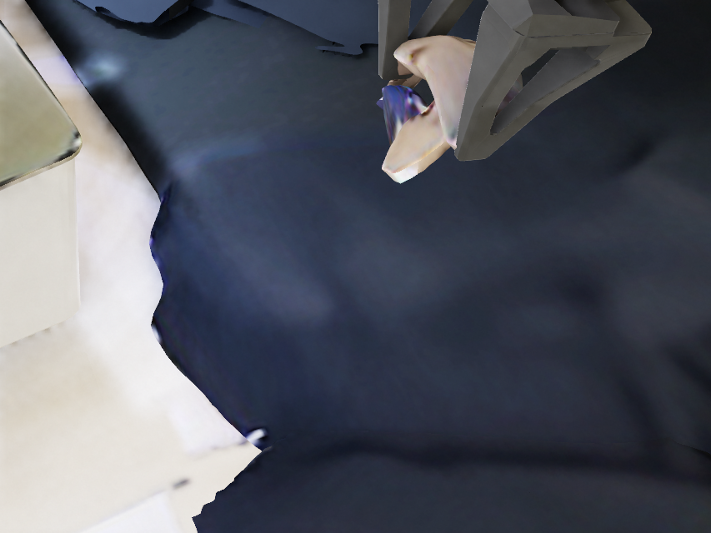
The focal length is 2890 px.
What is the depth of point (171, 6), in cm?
121.2
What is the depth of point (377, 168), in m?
1.143
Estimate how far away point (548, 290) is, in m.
1.115
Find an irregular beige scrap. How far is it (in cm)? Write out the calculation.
Position in the image: (409, 139)
Opposite edges: (406, 180), (433, 35)
Size in the image = √((433 − 406)² + (180 − 35)²) = 147 px
Real size ≈ 5.4 cm
Distance = focal length × real size ÷ size in the image = 2890 × 5.4 ÷ 147 = 106.2 cm
